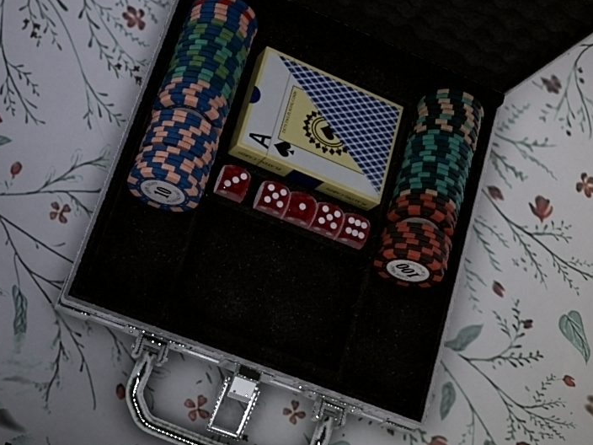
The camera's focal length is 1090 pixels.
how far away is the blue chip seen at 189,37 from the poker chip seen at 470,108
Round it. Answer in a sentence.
The distance separating the poker chip seen at 470,108 and the blue chip seen at 189,37 is roughly 17 cm.
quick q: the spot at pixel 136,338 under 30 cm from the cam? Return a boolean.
false
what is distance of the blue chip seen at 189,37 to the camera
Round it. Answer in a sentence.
The blue chip seen at 189,37 lies at roughly 60 cm from the camera.
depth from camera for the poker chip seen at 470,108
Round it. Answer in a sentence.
The estimated depth of the poker chip seen at 470,108 from the camera is 64 cm.
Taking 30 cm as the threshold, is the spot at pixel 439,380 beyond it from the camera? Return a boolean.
true
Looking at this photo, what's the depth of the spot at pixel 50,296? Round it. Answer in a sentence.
Looking through the camera, the spot at pixel 50,296 is about 57 cm away.
